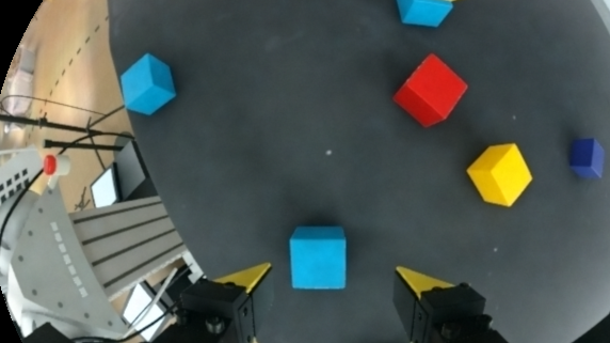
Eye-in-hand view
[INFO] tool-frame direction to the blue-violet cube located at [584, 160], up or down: up
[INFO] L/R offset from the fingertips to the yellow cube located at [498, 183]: 10.6 cm to the right
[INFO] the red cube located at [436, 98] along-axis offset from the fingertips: 1.8 cm
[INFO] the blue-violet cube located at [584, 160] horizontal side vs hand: right
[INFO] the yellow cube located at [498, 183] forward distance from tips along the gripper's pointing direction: 1.7 cm
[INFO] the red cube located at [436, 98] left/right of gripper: right
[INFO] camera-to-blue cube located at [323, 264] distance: 12.8 cm
